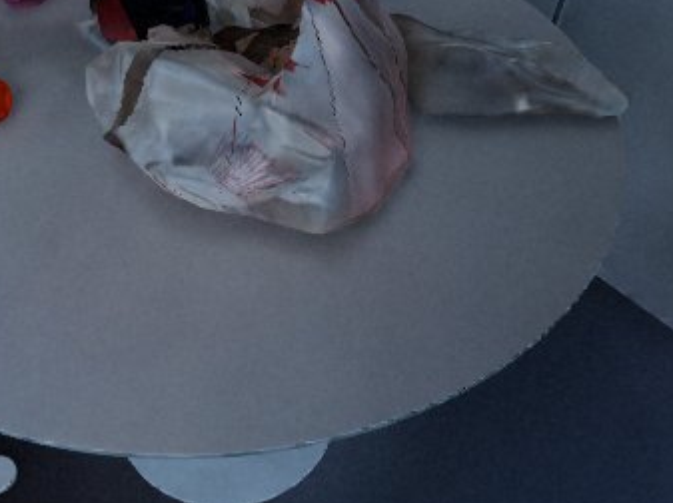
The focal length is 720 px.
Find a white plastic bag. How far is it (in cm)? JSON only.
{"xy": [338, 146], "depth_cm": 67.1}
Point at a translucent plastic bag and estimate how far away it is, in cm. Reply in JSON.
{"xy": [488, 76], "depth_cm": 83.5}
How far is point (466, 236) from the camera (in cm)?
72.5
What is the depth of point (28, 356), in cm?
64.3
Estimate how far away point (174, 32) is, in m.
0.730
